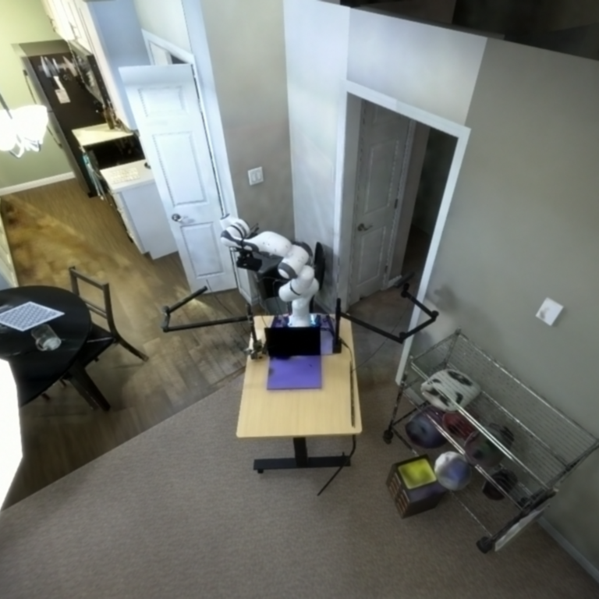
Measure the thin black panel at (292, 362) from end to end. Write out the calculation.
Real span ≈ 37.5 cm
Opposite edges: (292, 326), (293, 389)
Span in pixels = √((293 − 292)² + (389 − 326)²) = 63 px
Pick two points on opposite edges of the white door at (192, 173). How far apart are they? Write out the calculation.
Real span ≈ 45.7 cm
Opposite edges: (156, 182), (213, 169)
Span in pixels = √((213 − 156)² + (182 − 169)²) = 58 px
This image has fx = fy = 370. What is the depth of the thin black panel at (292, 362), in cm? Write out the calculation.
Depth = focal length × real span ÷ span in pixels = 370 × 37.5 ÷ 63 = 220.2 cm
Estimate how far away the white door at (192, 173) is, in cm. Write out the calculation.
Depth = focal length × real span ÷ span in pixels = 370 × 45.7 ÷ 58 = 291.5 cm
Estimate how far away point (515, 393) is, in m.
2.13
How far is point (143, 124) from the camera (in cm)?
265.2
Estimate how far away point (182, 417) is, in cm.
290.1
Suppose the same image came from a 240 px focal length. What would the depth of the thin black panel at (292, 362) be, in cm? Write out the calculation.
Depth = focal length × real span ÷ span in pixels = 240 × 37.5 ÷ 63 = 142.9 cm
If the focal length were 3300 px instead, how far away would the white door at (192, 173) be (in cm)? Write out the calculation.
Depth = focal length × real span ÷ span in pixels = 3300 × 45.7 ÷ 58 = 2600.2 cm
